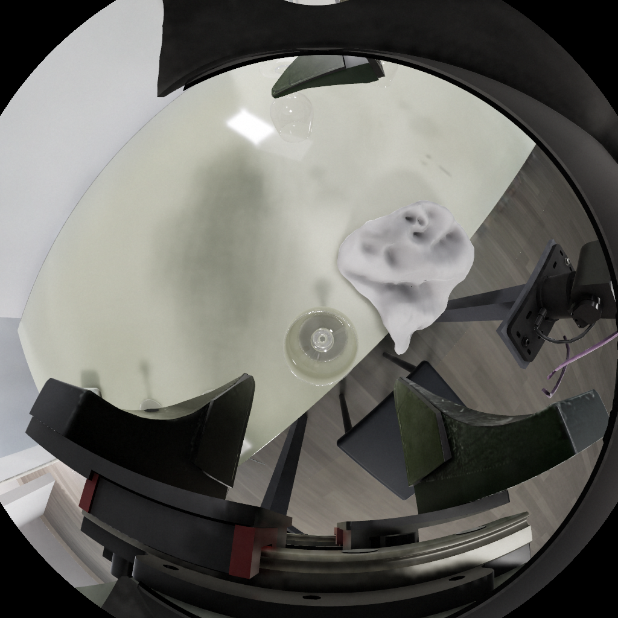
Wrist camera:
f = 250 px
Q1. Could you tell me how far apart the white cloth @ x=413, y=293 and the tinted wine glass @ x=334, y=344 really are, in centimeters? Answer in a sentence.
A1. The tinted wine glass @ x=334, y=344 lies at a distance from the white cloth @ x=413, y=293 of about 11cm.

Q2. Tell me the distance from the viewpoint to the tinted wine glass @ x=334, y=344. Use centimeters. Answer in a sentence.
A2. The distance from the camera to the tinted wine glass @ x=334, y=344 is 23cm.

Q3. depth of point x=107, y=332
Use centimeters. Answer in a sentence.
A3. As far as I can tell, point x=107, y=332 is 31cm from the camera.

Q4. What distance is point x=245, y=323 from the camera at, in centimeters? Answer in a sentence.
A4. As far as I can tell, point x=245, y=323 is 29cm from the camera.

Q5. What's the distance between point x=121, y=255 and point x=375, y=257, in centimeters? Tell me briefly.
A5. As the crow flies, point x=121, y=255 to point x=375, y=257 is 37cm.

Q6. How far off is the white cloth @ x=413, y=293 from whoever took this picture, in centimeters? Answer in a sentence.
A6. From the viewpoint of this photo, the white cloth @ x=413, y=293 is 27cm away.

